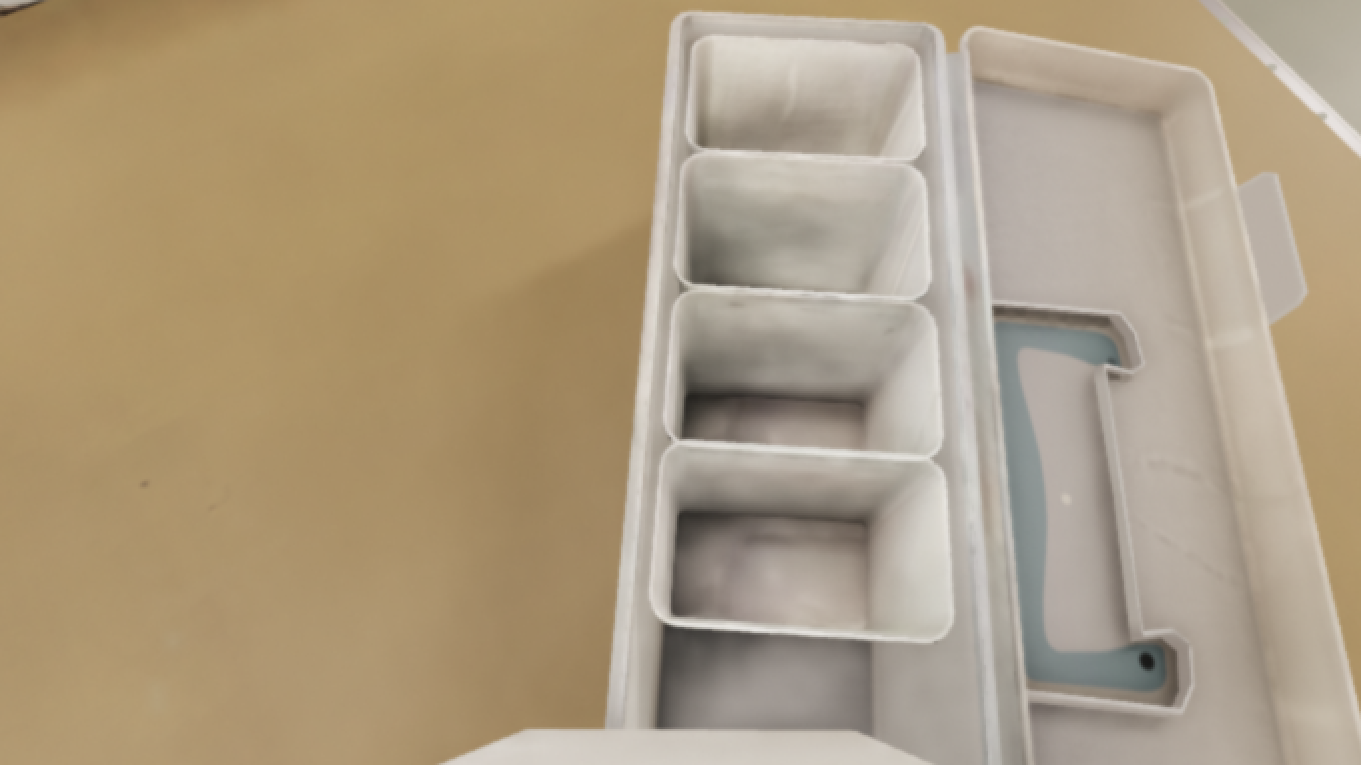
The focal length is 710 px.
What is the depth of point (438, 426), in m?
0.331
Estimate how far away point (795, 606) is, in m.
0.298
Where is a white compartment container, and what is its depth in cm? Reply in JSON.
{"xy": [773, 212], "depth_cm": 29.3}
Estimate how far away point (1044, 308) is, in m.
0.262
